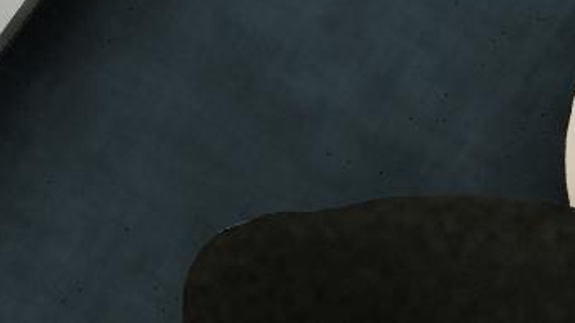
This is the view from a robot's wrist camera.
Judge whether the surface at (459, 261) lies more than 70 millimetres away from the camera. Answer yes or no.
Yes
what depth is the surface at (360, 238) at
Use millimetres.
135 millimetres
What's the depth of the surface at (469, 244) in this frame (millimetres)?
132 millimetres
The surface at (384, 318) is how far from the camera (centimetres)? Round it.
14 centimetres
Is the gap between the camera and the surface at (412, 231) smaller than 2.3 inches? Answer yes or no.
No
